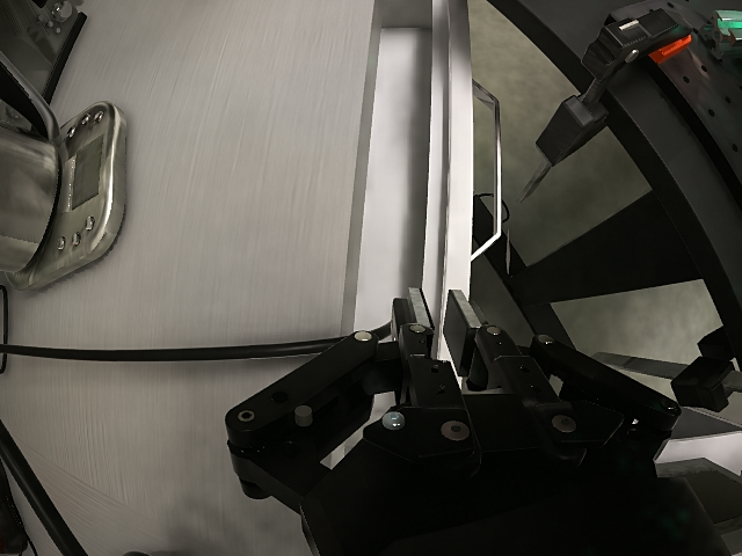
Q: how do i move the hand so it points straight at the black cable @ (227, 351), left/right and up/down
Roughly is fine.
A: 11 cm left, 4 cm down.
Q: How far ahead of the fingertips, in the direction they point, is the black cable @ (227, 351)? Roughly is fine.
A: 3 cm.
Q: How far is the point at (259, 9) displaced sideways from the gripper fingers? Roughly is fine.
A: 13 cm left.
